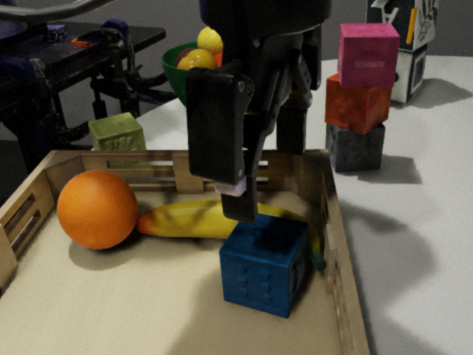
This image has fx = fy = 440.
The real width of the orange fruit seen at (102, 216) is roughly 7.1 centimeters.
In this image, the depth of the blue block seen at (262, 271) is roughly 32.5 centimeters.
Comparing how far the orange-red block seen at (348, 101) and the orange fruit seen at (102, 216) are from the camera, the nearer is the orange fruit.
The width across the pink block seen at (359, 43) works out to 6.3 centimeters.
